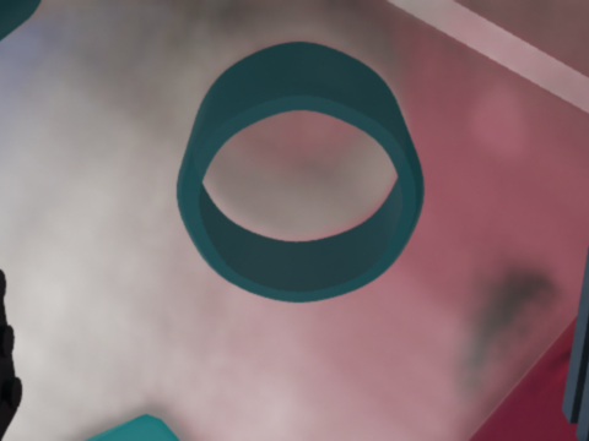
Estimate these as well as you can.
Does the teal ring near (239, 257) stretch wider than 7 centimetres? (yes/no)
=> No.
